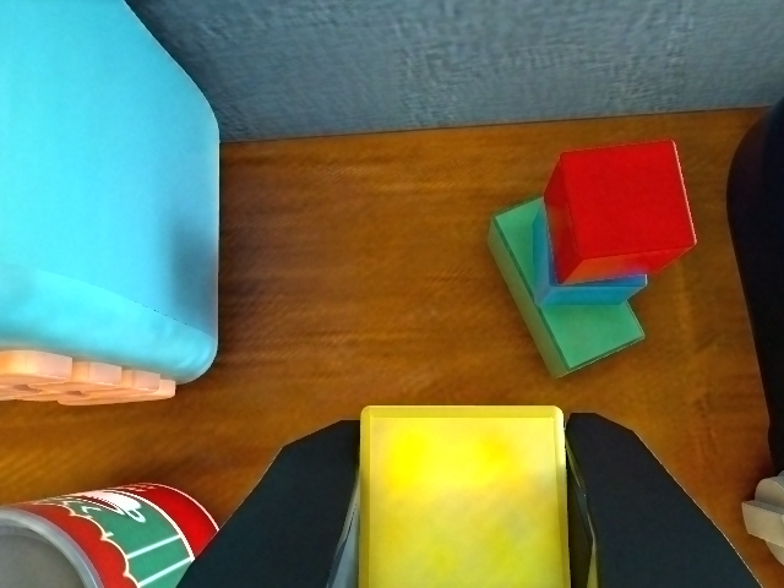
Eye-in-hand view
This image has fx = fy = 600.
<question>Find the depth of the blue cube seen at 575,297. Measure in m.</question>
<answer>0.191 metres</answer>
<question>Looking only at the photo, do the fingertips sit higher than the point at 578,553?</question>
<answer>yes</answer>
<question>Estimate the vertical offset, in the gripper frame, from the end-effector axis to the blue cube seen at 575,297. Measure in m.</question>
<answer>0.015 metres down</answer>
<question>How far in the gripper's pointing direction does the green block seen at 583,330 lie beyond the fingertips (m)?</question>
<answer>0.101 metres</answer>
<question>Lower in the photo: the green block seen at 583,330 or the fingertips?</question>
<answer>the fingertips</answer>
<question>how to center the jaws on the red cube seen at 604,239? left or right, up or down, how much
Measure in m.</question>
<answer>0.038 metres right, 0.016 metres up</answer>
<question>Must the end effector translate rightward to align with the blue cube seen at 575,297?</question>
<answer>yes</answer>
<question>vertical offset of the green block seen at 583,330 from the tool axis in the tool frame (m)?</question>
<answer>0.030 metres down</answer>
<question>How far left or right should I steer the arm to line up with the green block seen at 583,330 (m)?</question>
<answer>0.046 metres right</answer>
